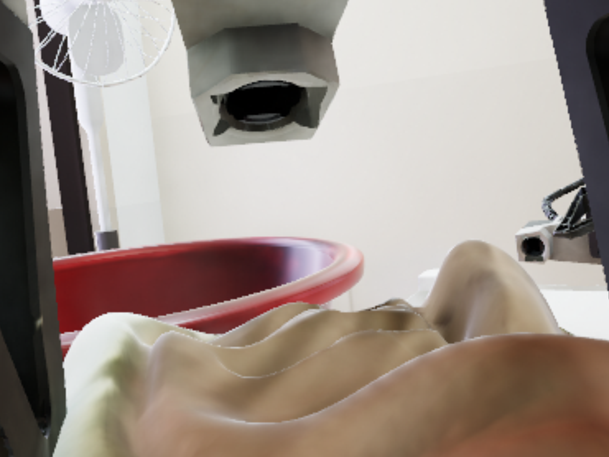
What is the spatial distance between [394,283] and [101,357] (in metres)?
1.867

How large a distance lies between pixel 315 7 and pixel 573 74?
62 millimetres

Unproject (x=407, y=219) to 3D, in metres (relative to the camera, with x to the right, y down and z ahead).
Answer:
(0.307, -0.025, 1.881)

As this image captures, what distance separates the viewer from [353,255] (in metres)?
0.398

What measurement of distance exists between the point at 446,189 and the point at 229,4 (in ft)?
5.721

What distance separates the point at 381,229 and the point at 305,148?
0.356m

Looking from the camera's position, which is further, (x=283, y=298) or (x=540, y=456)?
(x=283, y=298)

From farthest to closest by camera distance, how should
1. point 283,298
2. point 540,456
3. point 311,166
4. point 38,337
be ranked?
1. point 311,166
2. point 283,298
3. point 38,337
4. point 540,456

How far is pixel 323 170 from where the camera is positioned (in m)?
1.969

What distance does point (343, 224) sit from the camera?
1965mm

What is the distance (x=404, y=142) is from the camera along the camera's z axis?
1.856 m

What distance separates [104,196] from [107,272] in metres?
0.932

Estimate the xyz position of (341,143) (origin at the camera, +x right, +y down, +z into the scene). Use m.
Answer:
(0.111, -0.262, 1.934)

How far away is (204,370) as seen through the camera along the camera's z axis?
86 mm

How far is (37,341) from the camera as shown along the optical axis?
0.071 meters

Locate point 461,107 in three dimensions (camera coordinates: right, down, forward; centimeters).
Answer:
(43.8, -33.8, 177.9)

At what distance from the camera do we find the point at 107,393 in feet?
0.248

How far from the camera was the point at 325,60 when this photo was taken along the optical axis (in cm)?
14.5

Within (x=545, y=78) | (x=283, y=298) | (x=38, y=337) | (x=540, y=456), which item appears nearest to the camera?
(x=540, y=456)

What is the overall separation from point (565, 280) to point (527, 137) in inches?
15.91

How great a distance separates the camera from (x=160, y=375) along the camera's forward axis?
0.081 metres

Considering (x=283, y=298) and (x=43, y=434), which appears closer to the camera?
(x=43, y=434)
